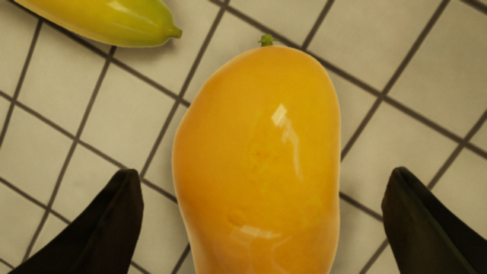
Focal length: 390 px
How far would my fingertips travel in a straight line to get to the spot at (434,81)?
roughly 8.4 cm

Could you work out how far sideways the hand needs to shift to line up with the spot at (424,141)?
7.1 cm to the right

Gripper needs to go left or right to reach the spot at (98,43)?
left

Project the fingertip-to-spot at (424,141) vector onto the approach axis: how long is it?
roughly 2.5 cm

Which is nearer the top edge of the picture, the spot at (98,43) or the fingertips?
the spot at (98,43)

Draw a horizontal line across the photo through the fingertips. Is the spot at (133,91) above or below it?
above

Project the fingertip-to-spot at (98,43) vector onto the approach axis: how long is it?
roughly 7.0 cm

